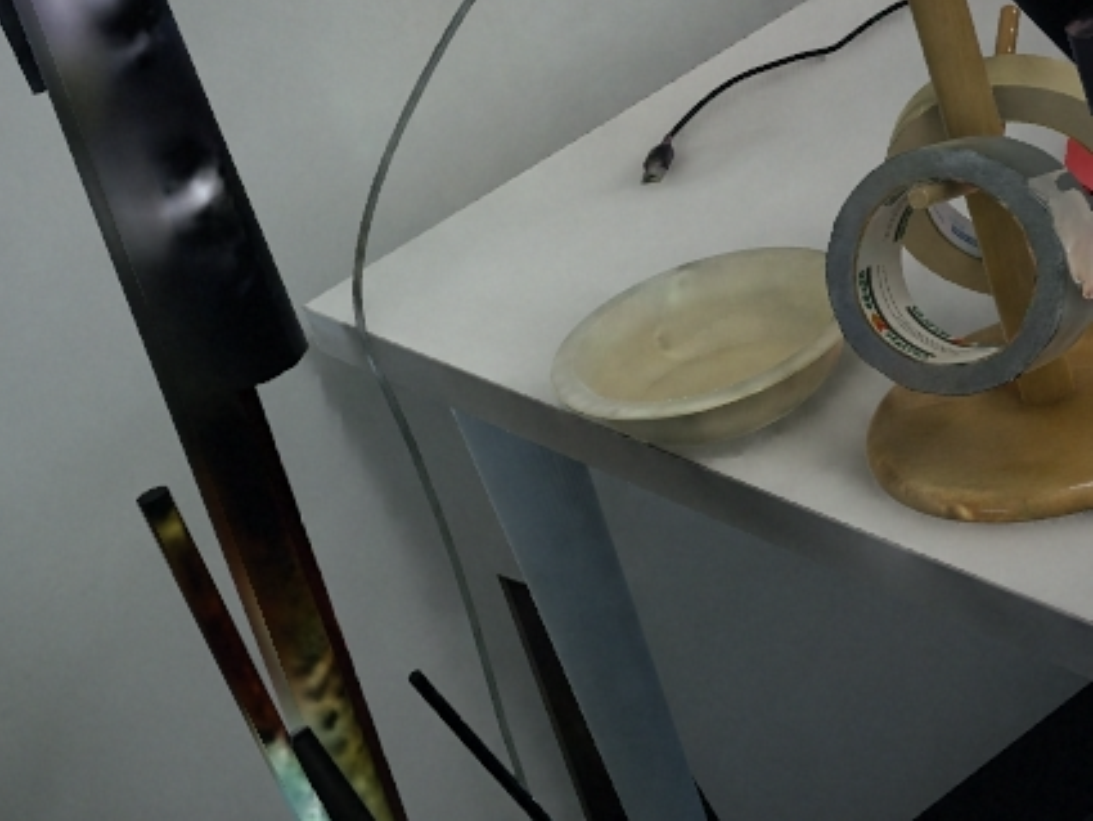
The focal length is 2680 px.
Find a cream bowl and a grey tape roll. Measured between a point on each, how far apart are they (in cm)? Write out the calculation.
Cream bowl: at (711, 371), depth ≈ 135.1 cm
Grey tape roll: at (870, 250), depth ≈ 112.4 cm
Offset across the image ≈ 6.0 cm
Depth offset = 135.1 − 112.4 = 22.7 cm
Total distance = √(offset across the image² + depth offset²) = √(6.0² + 22.7²) = 23.5 cm
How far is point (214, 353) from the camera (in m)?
0.872
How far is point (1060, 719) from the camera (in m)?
2.047
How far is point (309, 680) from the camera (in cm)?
92.1
